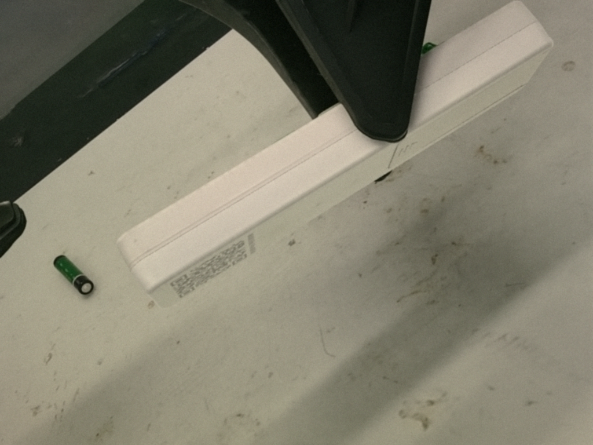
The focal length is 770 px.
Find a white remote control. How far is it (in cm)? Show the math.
Pixel: (317, 152)
Edges: (134, 277), (543, 29)
Apparent size = sqrt((543 - 134)^2 + (277 - 29)^2) = 478 px
True size ≈ 14.7 cm
Depth = focal length * true size / apparent size = 770 * 14.7 / 478 = 23.7 cm
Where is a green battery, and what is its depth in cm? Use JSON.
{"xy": [81, 286], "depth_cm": 47.5}
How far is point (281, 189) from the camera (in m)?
0.23
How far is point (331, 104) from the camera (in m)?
0.27
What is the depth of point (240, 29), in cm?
29.6
